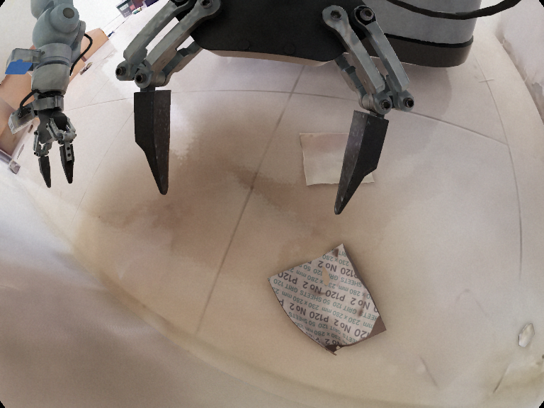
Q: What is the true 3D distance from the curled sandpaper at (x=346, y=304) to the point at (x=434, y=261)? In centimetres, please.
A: 11.9
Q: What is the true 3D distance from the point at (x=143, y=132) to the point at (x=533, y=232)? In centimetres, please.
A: 46.4
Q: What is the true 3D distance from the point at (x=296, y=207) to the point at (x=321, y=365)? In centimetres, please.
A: 18.9
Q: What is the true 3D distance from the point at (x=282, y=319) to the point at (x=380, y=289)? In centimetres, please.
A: 11.3
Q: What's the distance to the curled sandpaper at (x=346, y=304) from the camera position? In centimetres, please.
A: 21.6
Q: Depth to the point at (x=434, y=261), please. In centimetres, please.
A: 21.8
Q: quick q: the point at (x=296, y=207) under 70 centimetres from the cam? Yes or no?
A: yes
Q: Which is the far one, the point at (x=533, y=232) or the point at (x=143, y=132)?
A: point at (x=533, y=232)
